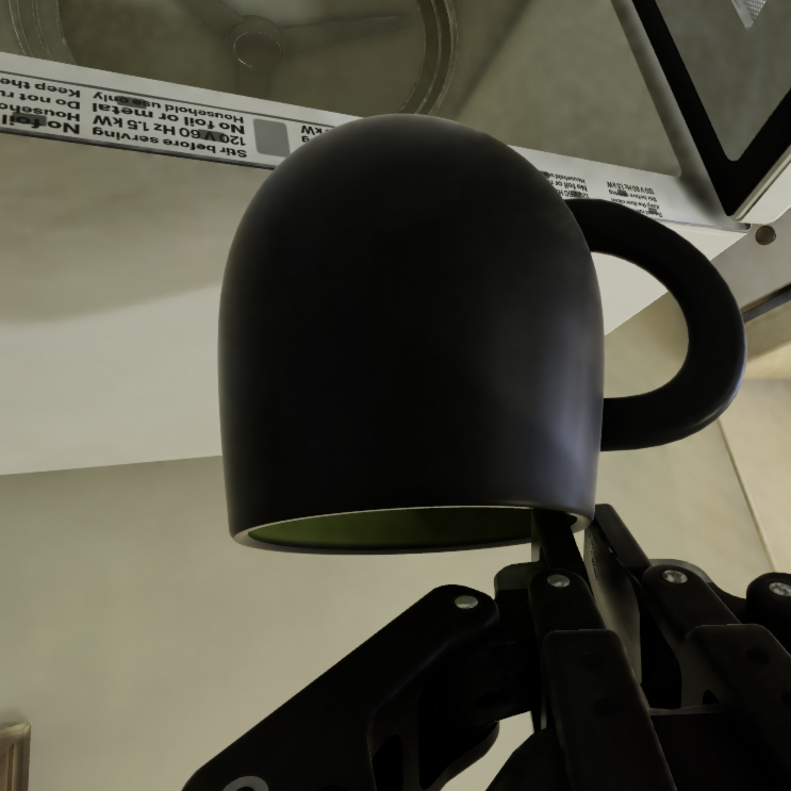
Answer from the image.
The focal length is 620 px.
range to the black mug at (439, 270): 12.8 cm
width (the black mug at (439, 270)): 13.2 cm
